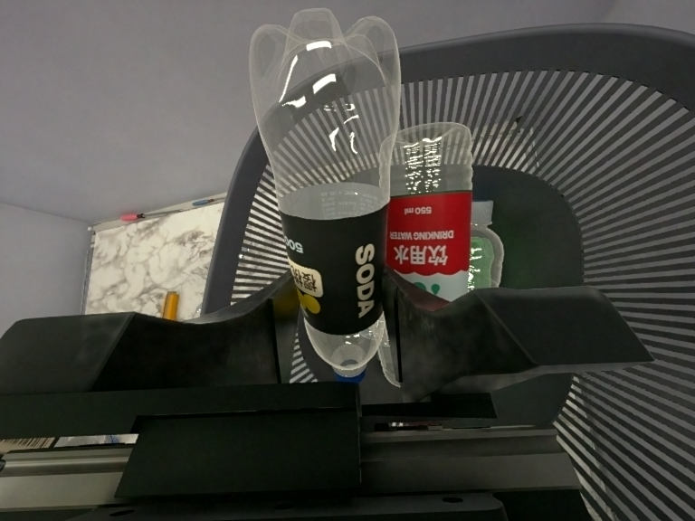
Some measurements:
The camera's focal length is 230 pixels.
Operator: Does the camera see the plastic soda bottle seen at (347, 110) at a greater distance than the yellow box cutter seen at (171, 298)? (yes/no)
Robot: no
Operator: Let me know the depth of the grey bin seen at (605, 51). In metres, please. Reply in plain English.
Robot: The grey bin seen at (605, 51) sits 0.103 metres from the camera.
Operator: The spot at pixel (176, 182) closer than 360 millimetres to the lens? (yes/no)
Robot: no
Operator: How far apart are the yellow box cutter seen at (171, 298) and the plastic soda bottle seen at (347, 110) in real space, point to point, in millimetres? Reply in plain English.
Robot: The real-world distance between the yellow box cutter seen at (171, 298) and the plastic soda bottle seen at (347, 110) is approximately 637 millimetres.
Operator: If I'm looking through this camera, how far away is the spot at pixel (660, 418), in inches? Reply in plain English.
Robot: In camera coordinates, the spot at pixel (660, 418) has a depth of 4.2 inches.
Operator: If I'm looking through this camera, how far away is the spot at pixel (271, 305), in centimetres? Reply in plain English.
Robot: Looking through the camera, the spot at pixel (271, 305) is about 10.0 centimetres away.
